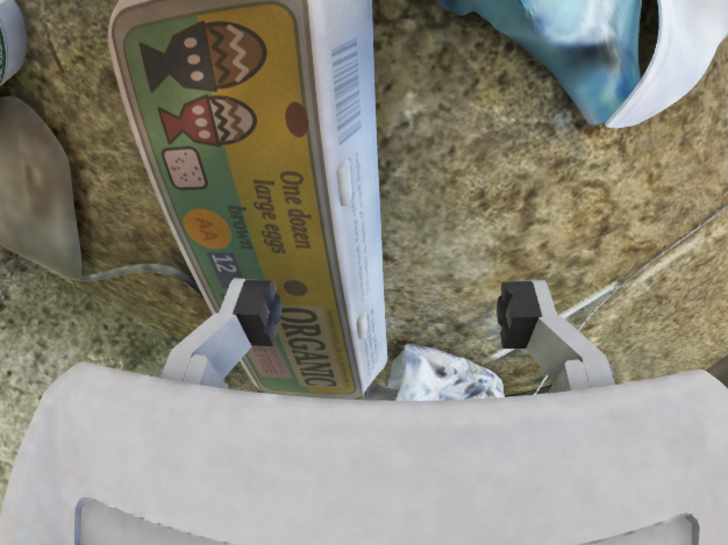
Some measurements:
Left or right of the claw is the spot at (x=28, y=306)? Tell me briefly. Easy: left.
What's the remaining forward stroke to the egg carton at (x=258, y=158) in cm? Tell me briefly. 3.4cm ahead.
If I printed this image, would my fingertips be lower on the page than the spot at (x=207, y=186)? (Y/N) Y.
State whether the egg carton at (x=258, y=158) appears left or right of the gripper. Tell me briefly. The egg carton at (x=258, y=158)? left.
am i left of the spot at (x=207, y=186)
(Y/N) N
